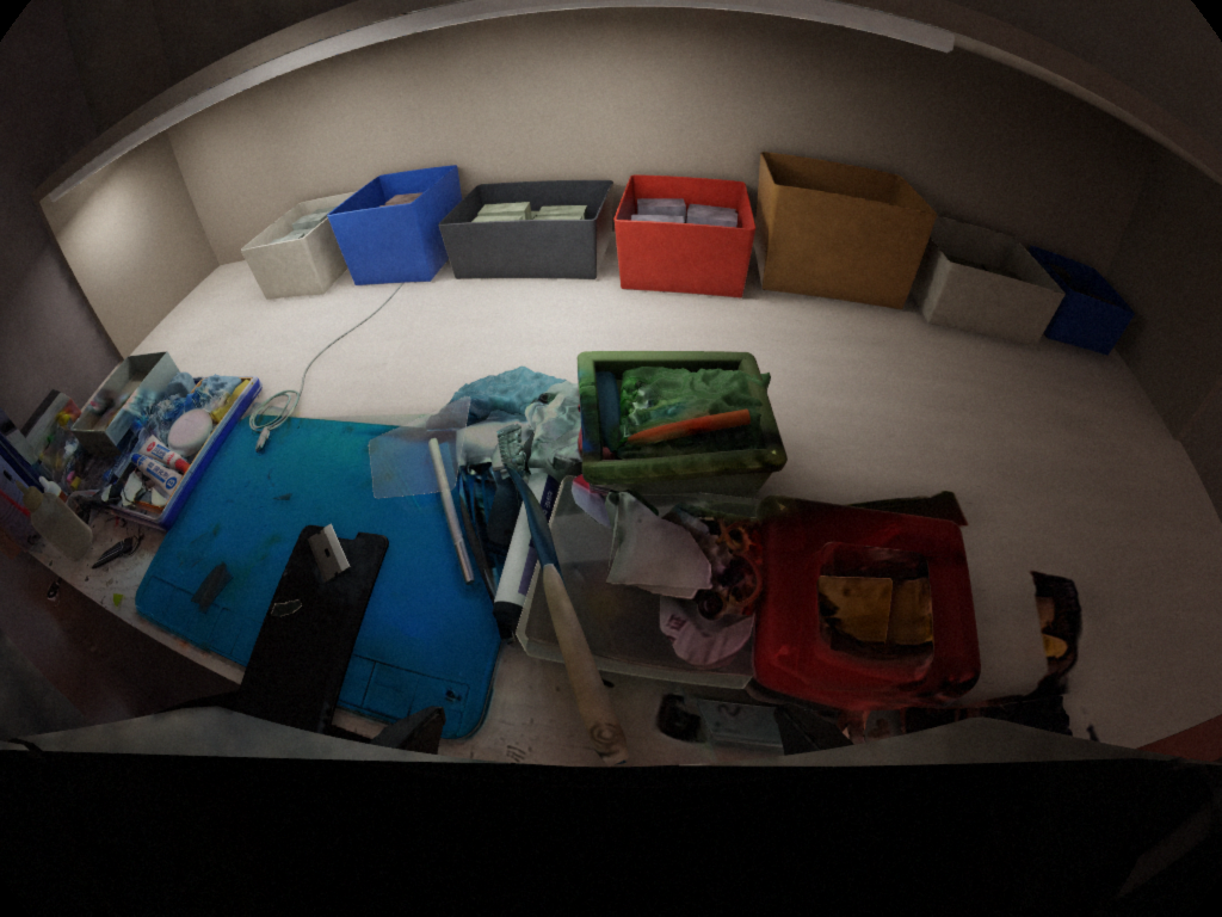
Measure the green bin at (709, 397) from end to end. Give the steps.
Actual size ~ 10.3 cm
Opposite edges: (581, 425), (777, 425)
Apparent size = 777 - 581 = 196 px
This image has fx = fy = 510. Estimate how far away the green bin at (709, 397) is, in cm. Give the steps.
Depth = focal length * actual size / apparent size = 510 * 10.3 / 196 = 26.8 cm
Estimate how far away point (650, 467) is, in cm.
24.5
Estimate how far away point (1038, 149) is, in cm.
35.0
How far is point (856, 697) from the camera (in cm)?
19.7
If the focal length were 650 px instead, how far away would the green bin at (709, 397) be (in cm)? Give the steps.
Depth = focal length * actual size / apparent size = 650 * 10.3 / 196 = 34.2 cm
